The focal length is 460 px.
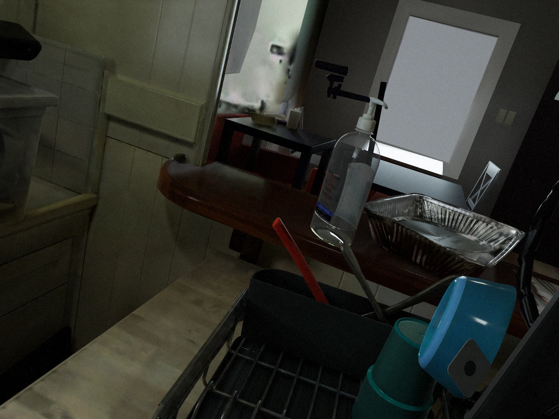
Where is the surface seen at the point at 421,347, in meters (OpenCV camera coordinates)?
(0.144, 0.139, 0.468)

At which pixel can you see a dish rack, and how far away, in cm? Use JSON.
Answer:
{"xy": [200, 366], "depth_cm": 56.2}

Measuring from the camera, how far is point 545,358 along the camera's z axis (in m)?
0.250

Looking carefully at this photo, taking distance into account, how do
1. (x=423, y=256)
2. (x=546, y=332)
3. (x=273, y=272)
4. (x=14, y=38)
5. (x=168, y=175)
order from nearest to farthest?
(x=546, y=332) → (x=14, y=38) → (x=273, y=272) → (x=423, y=256) → (x=168, y=175)

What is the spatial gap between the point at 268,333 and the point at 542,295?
1.725 ft

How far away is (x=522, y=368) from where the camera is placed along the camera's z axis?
24.8cm

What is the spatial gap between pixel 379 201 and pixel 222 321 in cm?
49.1

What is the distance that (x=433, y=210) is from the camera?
43.27 inches

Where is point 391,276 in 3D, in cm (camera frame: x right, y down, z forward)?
(19.8, 11.7, 81.5)

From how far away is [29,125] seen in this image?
0.899 m

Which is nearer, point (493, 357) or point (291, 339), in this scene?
point (493, 357)

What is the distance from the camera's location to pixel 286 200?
39.95 inches

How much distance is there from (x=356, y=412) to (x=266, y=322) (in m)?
0.172

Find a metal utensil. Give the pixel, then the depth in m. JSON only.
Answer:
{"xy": [357, 269], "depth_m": 0.643}

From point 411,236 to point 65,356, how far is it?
1.014 metres

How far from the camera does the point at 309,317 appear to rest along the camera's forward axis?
64.8cm

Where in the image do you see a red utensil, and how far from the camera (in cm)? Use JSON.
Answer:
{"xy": [288, 244], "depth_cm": 60.8}

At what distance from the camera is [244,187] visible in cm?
102.7

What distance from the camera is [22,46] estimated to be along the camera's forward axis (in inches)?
20.65

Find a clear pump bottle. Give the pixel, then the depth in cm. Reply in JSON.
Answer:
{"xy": [339, 178], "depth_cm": 81.5}

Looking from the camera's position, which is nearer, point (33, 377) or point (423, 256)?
point (423, 256)

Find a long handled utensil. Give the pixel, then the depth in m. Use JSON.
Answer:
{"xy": [429, 293], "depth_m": 0.636}
